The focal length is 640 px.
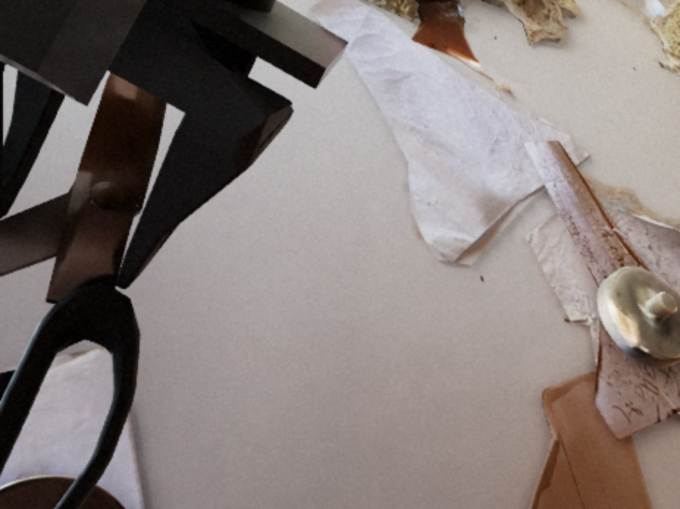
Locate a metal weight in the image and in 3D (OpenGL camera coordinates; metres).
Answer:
(657, 311), at (0.202, -0.036, -0.394)

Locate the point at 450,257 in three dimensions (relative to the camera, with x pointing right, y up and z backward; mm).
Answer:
(67, -2, -387)

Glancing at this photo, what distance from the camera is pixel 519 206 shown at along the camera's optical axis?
17.13 inches

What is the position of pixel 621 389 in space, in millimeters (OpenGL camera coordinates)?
(170, -82, -376)

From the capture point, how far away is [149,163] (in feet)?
0.81

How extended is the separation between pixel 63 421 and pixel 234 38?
18.5cm

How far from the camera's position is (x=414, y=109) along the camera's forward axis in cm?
45.0

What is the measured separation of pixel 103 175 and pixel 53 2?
0.15 m

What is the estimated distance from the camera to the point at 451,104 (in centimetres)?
46.8

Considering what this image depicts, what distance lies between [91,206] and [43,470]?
0.354 feet

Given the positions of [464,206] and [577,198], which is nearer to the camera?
[464,206]

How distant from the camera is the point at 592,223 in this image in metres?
0.45

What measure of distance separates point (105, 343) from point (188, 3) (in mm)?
109

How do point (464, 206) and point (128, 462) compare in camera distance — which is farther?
point (464, 206)

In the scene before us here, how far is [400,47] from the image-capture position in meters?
0.48

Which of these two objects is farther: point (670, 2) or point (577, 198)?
point (670, 2)

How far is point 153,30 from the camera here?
0.521 feet

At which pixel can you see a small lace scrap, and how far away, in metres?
[541, 27], 0.572 metres

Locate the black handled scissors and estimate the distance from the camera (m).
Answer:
(107, 206), 0.226 m

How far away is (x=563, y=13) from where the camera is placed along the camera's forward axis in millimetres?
611
